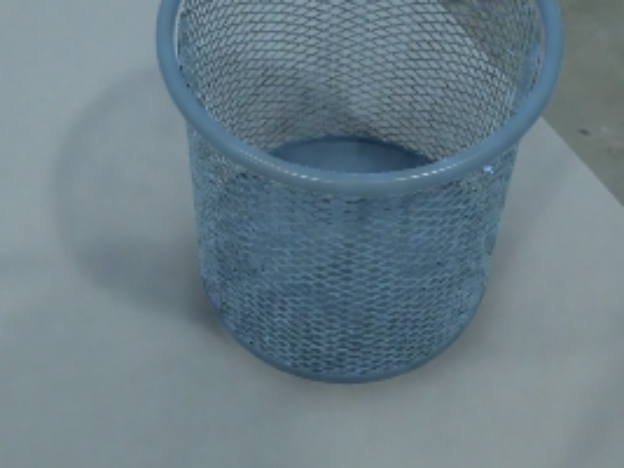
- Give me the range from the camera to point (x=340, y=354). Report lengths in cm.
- 34.6 cm.
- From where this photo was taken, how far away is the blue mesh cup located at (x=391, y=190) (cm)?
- 26.3 cm.
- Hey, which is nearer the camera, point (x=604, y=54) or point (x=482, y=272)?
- Point (x=482, y=272).
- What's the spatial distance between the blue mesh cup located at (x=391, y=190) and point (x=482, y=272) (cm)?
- 8.1 cm.
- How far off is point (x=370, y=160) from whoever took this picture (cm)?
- 38.2 cm.
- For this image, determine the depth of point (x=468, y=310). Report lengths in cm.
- 34.5 cm.
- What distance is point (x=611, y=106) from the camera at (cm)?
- 175.1 cm.
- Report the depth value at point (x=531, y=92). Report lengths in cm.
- 27.6 cm.
